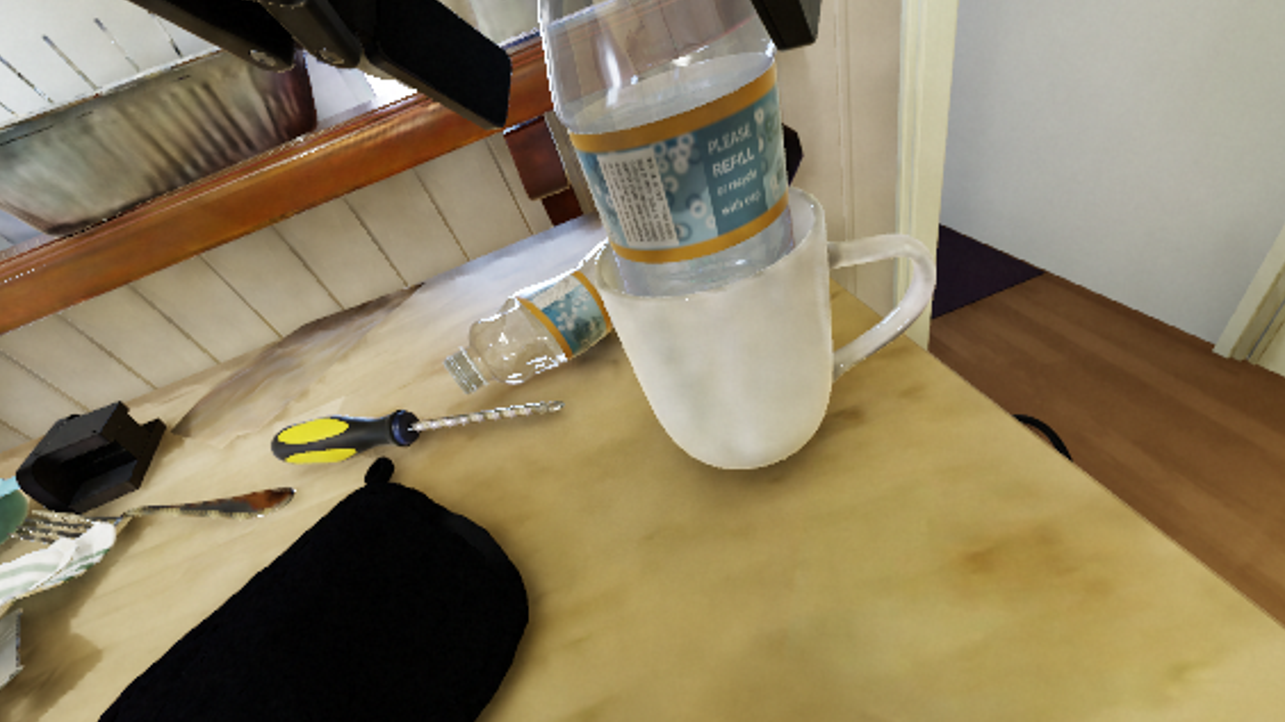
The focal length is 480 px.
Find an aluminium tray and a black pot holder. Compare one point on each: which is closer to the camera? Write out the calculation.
Aluminium tray: pixel (69, 178), depth ≈ 31.0 cm
Black pot holder: pixel (352, 695), depth ≈ 17.9 cm
Comparison: 17.9 < 31.0
Closer to the camera: black pot holder
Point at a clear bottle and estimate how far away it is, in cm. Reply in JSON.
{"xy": [516, 333], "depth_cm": 28.0}
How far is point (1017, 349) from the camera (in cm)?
136.8
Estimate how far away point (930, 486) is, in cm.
18.2
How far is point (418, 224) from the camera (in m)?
0.544
